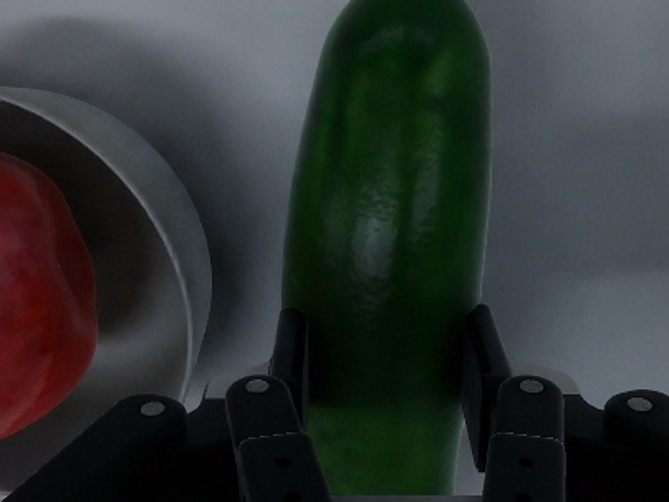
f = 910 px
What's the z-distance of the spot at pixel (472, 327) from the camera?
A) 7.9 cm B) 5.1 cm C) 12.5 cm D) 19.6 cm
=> D) 19.6 cm
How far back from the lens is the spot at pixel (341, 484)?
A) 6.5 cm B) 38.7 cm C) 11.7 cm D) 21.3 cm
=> D) 21.3 cm
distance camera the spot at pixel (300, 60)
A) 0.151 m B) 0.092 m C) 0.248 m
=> C) 0.248 m
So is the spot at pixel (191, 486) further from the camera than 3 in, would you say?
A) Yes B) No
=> A) Yes
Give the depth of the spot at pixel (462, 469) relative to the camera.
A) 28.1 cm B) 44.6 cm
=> A) 28.1 cm
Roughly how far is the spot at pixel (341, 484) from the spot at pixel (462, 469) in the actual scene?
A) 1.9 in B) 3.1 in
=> B) 3.1 in
